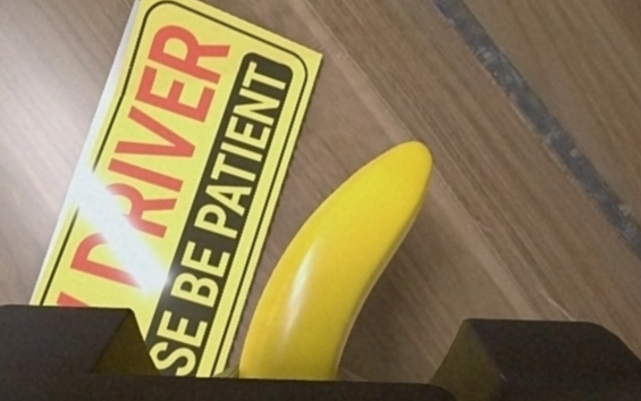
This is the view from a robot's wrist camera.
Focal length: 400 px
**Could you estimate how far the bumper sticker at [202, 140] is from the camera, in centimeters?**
21.3cm.

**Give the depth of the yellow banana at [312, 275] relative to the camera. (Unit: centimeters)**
13.0cm.

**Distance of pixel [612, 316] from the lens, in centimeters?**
24.9cm.

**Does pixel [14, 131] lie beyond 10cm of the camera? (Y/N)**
Y.

